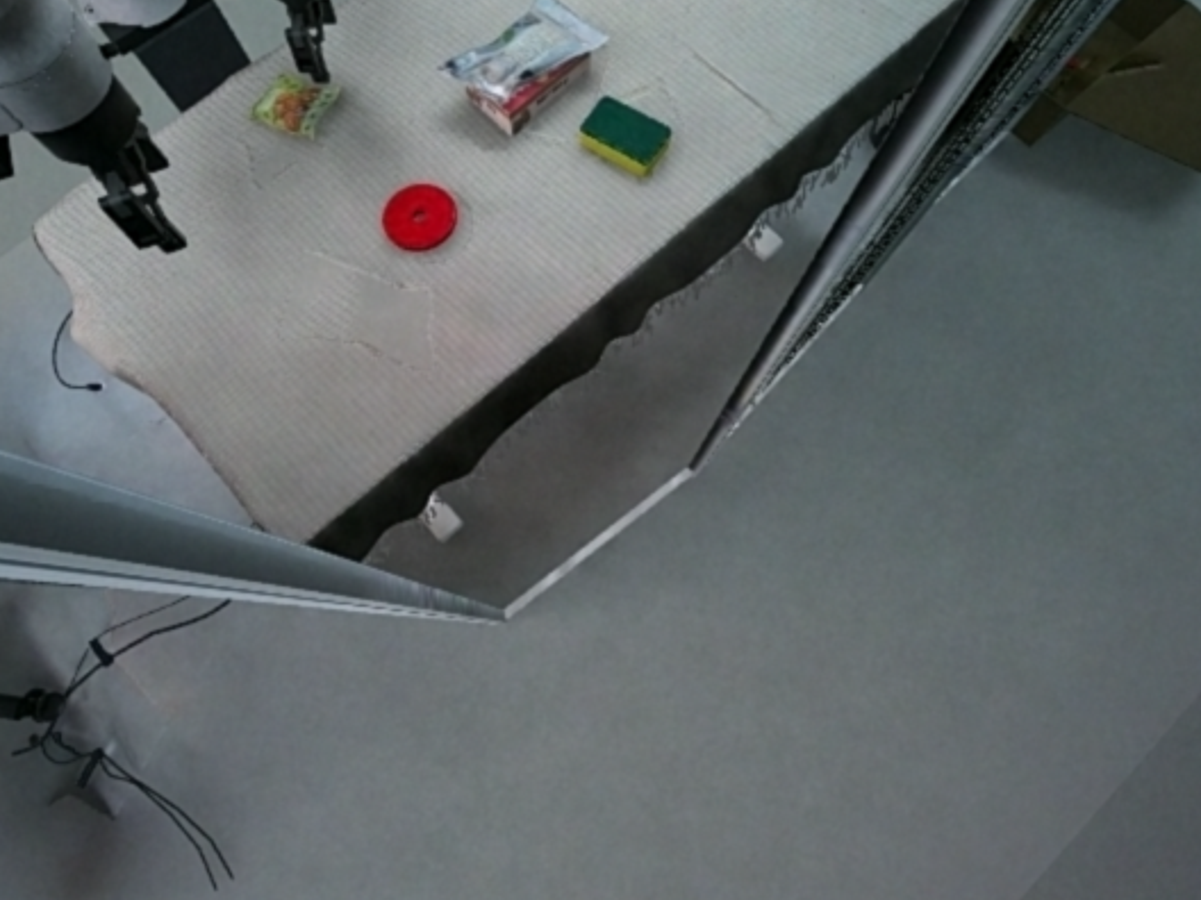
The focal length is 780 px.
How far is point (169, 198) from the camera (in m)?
1.046
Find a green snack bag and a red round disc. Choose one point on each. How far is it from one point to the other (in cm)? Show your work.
Green snack bag: pixel (303, 103), depth ≈ 106.3 cm
Red round disc: pixel (417, 232), depth ≈ 99.7 cm
Gap in the image plane ≈ 25.3 cm
Depth gap = 106.3 - 99.7 = 6.6 cm
Distance = √(gap in the image plane² + depth gap²) = √(25.3² + 6.6²) = 26.1 cm
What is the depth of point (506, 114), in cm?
100.3
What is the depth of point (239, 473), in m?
0.925
